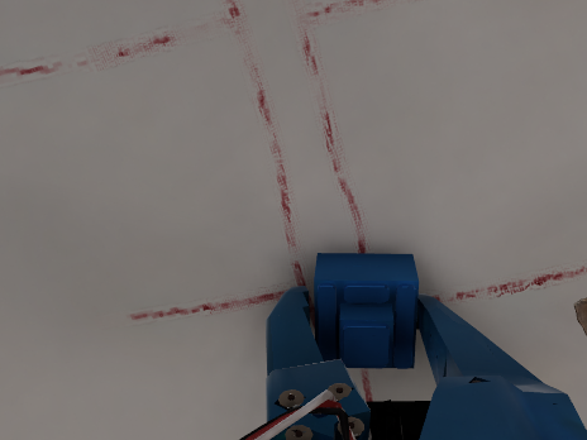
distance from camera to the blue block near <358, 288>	0.18 m
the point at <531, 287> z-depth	0.20 m
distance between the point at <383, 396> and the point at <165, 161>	0.11 m
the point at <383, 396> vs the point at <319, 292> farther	the point at <383, 396>
